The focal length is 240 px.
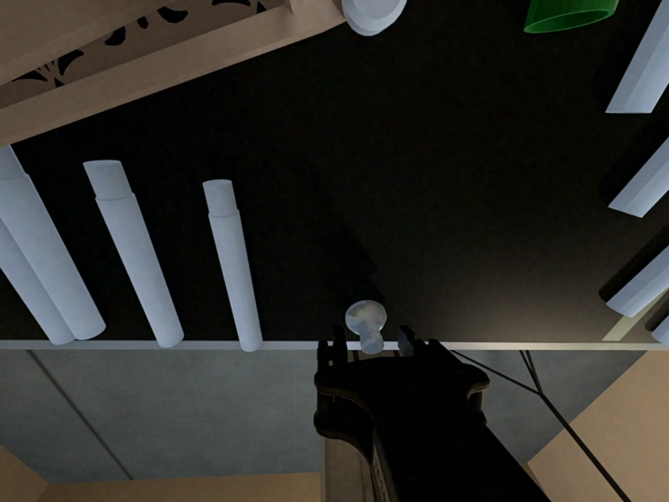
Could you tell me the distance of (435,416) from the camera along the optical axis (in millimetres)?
94

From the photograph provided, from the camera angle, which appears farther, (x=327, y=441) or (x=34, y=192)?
(x=327, y=441)

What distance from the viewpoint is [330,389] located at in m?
0.110

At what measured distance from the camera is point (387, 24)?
0.072 m

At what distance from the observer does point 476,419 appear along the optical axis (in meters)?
0.093

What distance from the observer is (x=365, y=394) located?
4.18 inches

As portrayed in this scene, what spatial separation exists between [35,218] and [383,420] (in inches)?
8.43

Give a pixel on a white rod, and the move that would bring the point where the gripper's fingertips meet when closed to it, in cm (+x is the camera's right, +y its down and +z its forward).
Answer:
[45,243], offset (-20.4, -7.4, -4.7)

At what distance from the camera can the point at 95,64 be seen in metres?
0.114

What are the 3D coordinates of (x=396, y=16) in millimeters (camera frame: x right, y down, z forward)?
(19, -70, 72)

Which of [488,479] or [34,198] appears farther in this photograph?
[34,198]

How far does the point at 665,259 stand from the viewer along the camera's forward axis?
18.6 cm

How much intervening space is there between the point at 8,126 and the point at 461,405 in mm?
211

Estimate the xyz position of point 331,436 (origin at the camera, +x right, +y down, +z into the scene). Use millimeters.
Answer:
(-1, 87, 112)

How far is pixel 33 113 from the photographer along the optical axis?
0.090 meters

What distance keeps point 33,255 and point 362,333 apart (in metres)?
0.215

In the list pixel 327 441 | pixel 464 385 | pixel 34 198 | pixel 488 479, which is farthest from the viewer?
pixel 327 441

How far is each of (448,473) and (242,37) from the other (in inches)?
6.17
